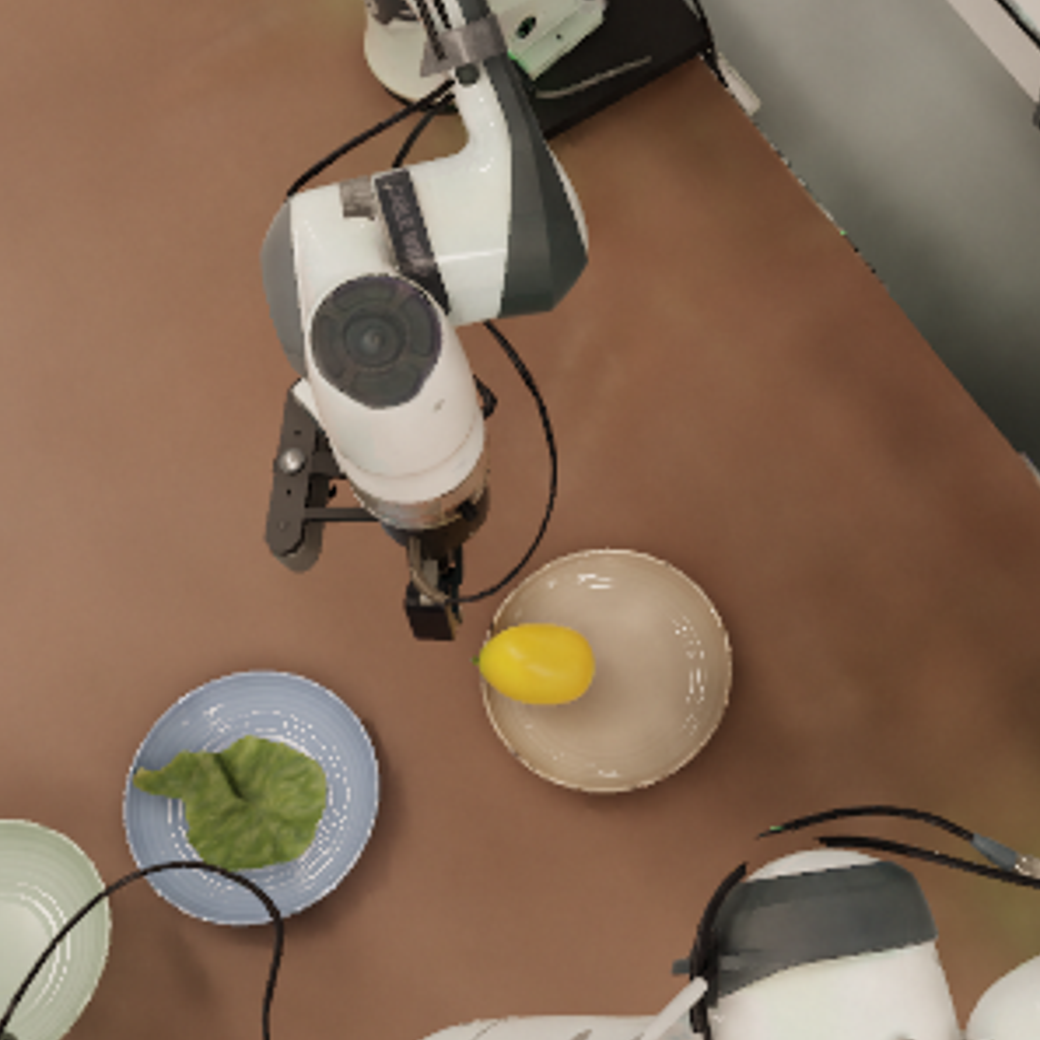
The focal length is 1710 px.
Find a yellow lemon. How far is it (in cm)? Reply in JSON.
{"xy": [555, 663], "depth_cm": 131.9}
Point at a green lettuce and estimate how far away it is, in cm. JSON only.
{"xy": [236, 803], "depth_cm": 134.2}
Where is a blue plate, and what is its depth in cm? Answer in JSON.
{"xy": [253, 695], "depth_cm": 137.2}
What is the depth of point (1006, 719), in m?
1.366
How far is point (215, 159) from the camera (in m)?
1.569
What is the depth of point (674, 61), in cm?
157.5
